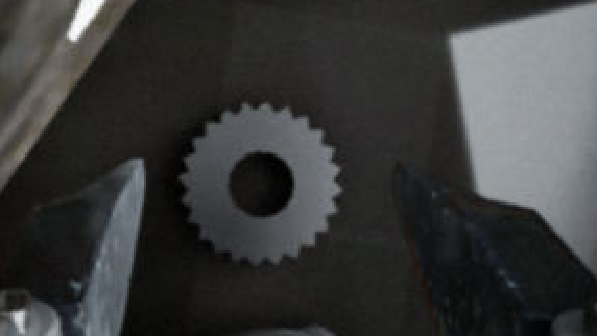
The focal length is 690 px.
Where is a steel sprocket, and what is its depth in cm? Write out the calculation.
Location: (303, 153)
Endpoints: (194, 147), (327, 221)
Span in the image = √((327 − 194)² + (221 − 147)²) = 152 px
Actual span ≈ 3.7 cm
Distance from the camera = focal length × actual span ÷ span in the image = 690 × 3.7 ÷ 152 = 16.8 cm
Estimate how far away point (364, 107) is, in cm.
17.4
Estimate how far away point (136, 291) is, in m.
0.17
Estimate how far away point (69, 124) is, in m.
0.17
